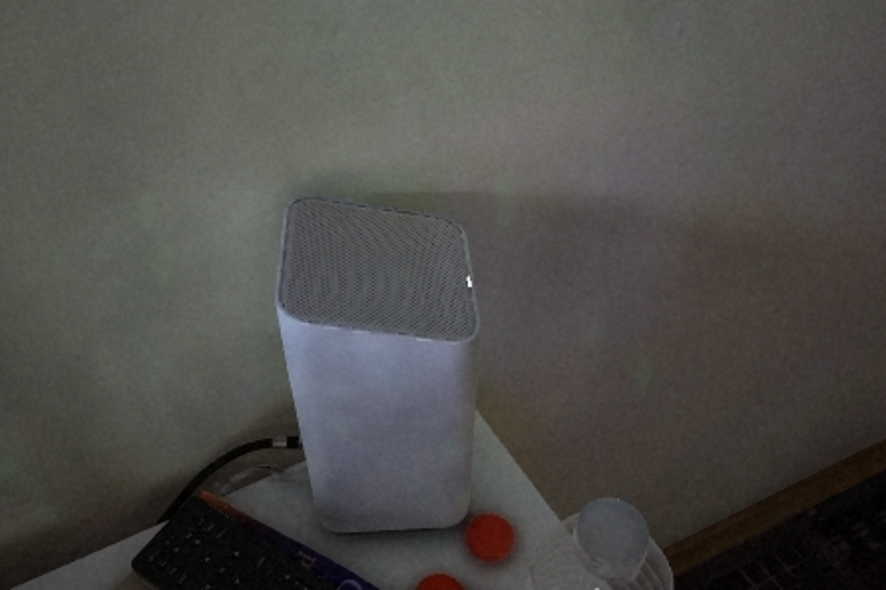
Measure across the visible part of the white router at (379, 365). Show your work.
Actual size: about 10.0 cm
Edge pixels: (286, 365), (477, 365)
Apparent size = 477 - 286 = 191 px
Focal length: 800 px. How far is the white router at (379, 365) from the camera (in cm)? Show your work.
Depth = focal length * actual size / apparent size = 800 * 10.0 / 191 = 41.9 cm
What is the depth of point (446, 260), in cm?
45.0
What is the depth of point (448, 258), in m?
0.452
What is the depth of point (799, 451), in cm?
113.8
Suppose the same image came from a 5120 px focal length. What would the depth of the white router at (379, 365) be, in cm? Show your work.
Depth = focal length * actual size / apparent size = 5120 * 10.0 / 191 = 268.1 cm
